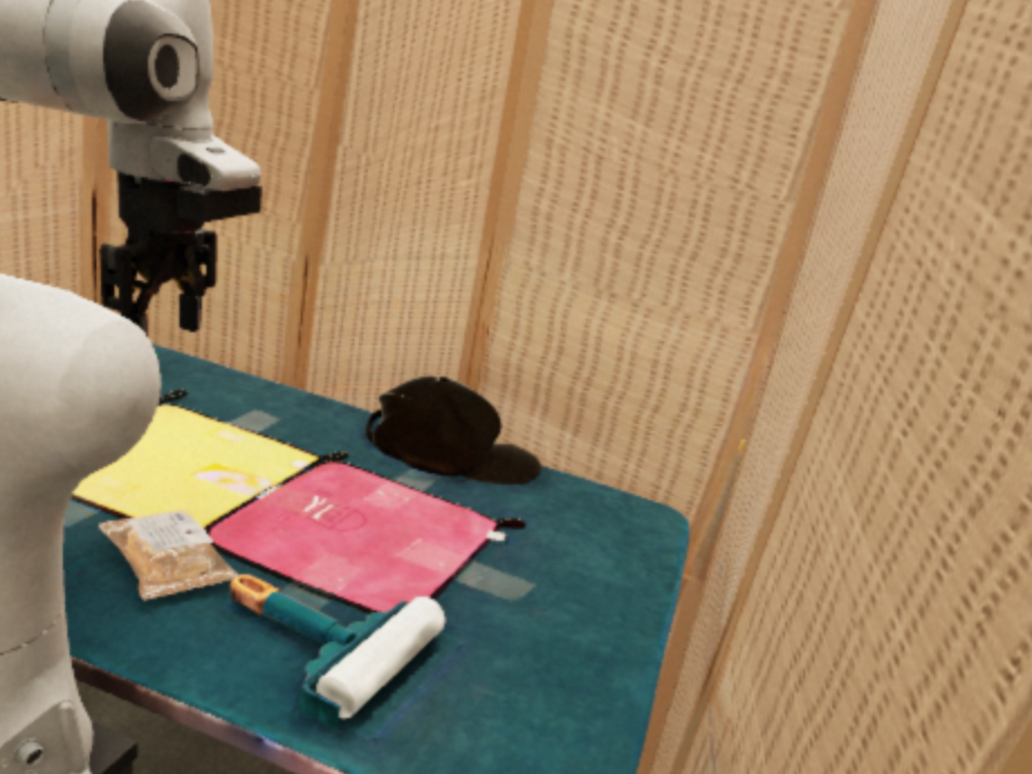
### I need the length of the black cap.
a. 98.0 centimeters
b. 27.6 centimeters
c. 52.0 centimeters
b.

